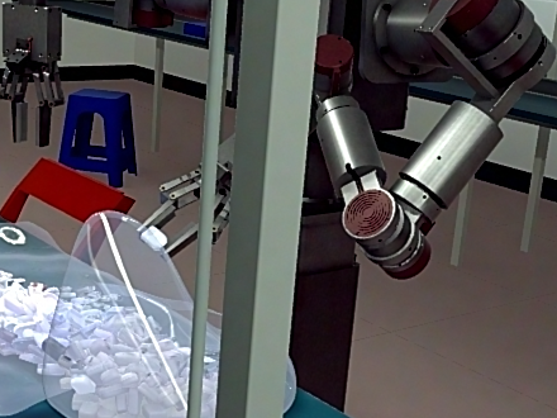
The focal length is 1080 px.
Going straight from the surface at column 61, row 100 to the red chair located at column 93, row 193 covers 0.81 metres.
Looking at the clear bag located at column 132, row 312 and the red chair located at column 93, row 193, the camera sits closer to the clear bag.
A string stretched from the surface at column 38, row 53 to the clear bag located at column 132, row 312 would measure 0.53 metres.
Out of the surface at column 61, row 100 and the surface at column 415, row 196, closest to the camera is the surface at column 415, row 196.
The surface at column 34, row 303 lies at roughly 1.49 metres from the camera.
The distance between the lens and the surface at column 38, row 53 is 1.61 metres.
